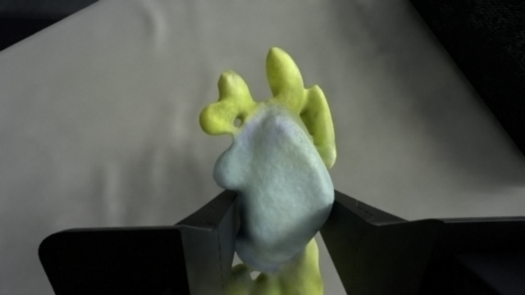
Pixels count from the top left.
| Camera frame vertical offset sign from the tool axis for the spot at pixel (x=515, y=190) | down |
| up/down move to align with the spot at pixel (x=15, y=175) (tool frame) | down by 3.5 centimetres |
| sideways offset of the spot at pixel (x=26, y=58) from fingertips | left by 30.9 centimetres |
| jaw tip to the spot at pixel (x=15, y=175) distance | 31.7 centimetres |
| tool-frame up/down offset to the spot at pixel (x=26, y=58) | up by 10.3 centimetres |
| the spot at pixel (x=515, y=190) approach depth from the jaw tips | 3.8 centimetres |
